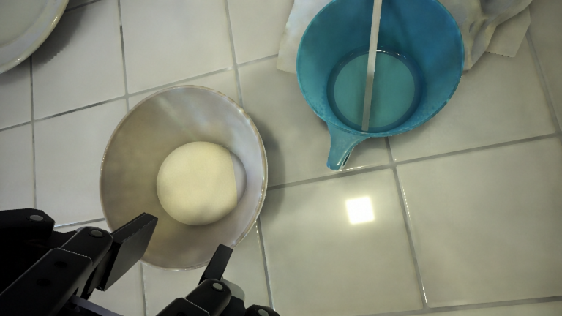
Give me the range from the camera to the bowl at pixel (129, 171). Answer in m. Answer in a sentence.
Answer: Along the camera's viewing axis, the bowl at pixel (129, 171) is 0.260 metres out.
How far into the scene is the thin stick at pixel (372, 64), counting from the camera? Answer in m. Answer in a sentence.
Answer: The thin stick at pixel (372, 64) lies at roughly 0.229 metres from the camera.
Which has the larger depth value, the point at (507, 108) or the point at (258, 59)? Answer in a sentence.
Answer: Of the pair the point at (507, 108) and the point at (258, 59), the one farther out is the point at (258, 59).
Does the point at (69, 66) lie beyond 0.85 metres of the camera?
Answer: No.
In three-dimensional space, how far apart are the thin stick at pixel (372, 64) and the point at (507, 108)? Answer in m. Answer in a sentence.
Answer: The distance from the thin stick at pixel (372, 64) to the point at (507, 108) is 0.104 metres.
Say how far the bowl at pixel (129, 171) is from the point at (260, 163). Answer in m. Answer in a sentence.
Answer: The vector from the bowl at pixel (129, 171) to the point at (260, 163) has a length of 0.105 metres.
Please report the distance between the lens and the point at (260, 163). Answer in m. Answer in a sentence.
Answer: Along the camera's viewing axis, the point at (260, 163) is 0.241 metres out.
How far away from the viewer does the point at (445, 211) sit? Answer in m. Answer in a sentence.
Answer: The point at (445, 211) lies at roughly 0.241 metres from the camera.
